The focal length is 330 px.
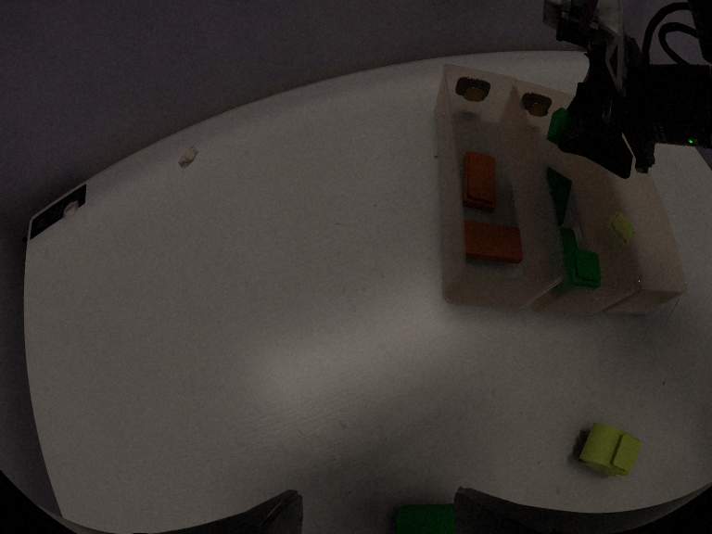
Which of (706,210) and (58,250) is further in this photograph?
(706,210)

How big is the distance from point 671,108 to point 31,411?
652mm

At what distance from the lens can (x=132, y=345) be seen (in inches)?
9.60

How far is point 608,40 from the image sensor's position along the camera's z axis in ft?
0.384

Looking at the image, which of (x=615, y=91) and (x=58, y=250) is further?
(x=58, y=250)

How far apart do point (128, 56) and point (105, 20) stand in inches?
2.00

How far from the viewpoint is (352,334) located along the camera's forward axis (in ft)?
0.827

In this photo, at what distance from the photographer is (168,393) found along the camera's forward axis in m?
0.229

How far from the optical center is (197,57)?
0.916 feet

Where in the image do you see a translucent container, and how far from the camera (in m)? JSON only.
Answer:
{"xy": [485, 124], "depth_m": 0.341}

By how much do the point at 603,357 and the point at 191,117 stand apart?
522mm

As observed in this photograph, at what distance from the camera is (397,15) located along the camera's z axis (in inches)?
12.94

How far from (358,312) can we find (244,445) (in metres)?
0.139

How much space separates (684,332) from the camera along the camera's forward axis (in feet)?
0.795

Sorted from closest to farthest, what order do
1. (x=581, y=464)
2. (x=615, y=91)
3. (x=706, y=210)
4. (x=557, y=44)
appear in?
(x=615, y=91), (x=581, y=464), (x=706, y=210), (x=557, y=44)

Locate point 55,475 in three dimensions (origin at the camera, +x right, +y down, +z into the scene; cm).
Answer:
(-30.5, 21.1, 18.5)

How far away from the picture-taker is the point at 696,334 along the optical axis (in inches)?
9.46

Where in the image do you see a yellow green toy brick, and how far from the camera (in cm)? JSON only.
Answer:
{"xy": [603, 446], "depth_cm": 17.7}

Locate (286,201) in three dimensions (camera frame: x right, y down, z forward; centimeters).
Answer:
(-6.5, -6.1, 29.9)
